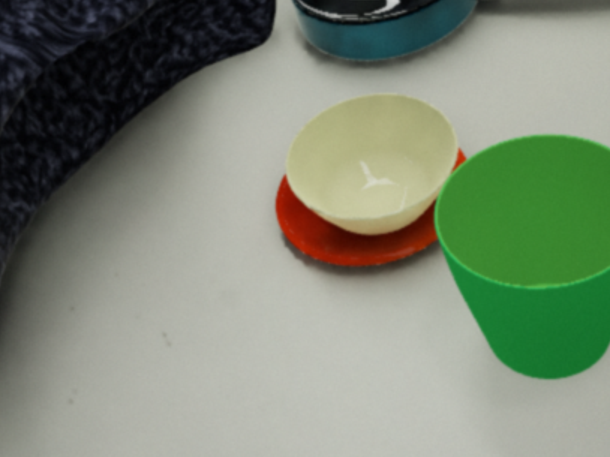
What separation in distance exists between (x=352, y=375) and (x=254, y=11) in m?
0.264

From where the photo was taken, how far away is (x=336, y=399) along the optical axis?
424mm

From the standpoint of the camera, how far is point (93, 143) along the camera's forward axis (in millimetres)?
564

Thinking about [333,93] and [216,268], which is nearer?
[216,268]

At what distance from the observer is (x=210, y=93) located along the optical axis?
0.590 meters

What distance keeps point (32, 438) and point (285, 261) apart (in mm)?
150

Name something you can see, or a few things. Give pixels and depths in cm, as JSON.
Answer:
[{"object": "teal frying pan", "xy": [406, 29], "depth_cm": 55.0}, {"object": "small cream bowl", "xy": [391, 180], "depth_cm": 49.7}, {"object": "green cup", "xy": [573, 225], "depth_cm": 41.3}]

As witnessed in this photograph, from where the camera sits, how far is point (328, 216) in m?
0.446

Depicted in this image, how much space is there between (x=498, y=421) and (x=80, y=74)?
12.43 inches

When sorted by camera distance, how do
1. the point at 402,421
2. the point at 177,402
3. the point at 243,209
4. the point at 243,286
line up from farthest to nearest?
1. the point at 243,209
2. the point at 243,286
3. the point at 177,402
4. the point at 402,421

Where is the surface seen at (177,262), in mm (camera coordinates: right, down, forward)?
(-67, 18, 501)

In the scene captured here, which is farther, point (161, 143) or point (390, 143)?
point (161, 143)

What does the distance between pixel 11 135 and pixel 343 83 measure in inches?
7.56

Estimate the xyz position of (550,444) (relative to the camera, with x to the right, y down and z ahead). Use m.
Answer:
(0.097, 0.086, 0.389)

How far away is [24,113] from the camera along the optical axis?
53.0cm

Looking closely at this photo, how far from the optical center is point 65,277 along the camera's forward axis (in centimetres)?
51.3

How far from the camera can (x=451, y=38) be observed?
1.871 feet

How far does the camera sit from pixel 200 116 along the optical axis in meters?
0.578
